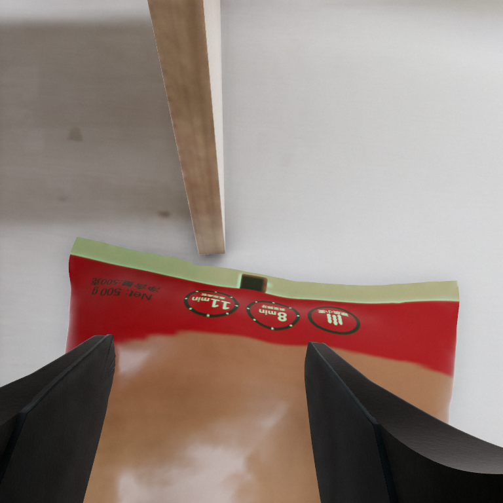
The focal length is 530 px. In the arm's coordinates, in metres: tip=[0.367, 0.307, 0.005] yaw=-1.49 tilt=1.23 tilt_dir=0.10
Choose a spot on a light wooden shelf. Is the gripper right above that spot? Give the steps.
Light wooden shelf: at (198, 25)
Spot straight below the gripper: (218, 374)
Offset right in the picture ≈ -0.004 m
Offset up in the picture ≈ 0.073 m
Picture right, in the arm's axes = (cos(yaw), sin(yaw)) = (cos(-1.49), sin(-1.49)) = (0.081, -0.997)
Picture up, in the arm's axes = (-sin(yaw), cos(yaw)) = (0.997, 0.081)
Move = offset right × picture right + offset up × picture up = -0.004 × (0.081, -0.997) + 0.073 × (0.997, 0.081) = (0.072, 0.010) m
New position = tip + move = (0.367, 0.307) + (0.072, 0.010) = (0.439, 0.317) m
Length of the move = √(0.072² + 0.010²) = 0.073 m
Lined up (within 0.02 m)? 0.073 ≥ 0.02, so no
